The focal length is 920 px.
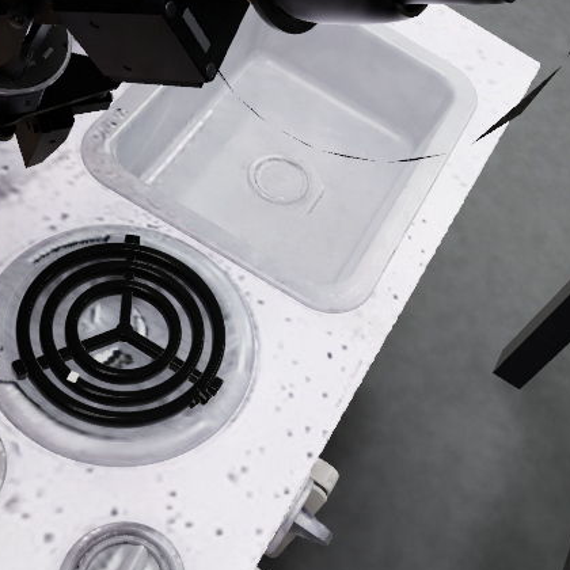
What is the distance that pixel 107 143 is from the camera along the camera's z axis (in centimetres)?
52.9

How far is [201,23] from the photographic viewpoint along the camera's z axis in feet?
0.75

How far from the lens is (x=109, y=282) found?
472 mm

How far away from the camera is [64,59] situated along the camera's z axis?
33.0 centimetres

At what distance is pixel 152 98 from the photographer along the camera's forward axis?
1.827 feet

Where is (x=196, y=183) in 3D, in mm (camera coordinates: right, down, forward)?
(-58, -68, 618)

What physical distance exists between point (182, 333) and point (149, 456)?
0.07 m

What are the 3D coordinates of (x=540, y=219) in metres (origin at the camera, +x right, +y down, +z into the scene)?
(0.373, -0.096, 1.304)

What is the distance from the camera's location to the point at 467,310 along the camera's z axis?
118.3cm

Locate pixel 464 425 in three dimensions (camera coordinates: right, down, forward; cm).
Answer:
(21.7, 16.8, 109.0)

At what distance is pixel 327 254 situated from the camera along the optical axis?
615 millimetres

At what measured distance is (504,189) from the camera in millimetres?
1317

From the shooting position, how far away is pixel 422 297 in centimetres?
117.4

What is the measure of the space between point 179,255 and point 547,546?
0.72 m
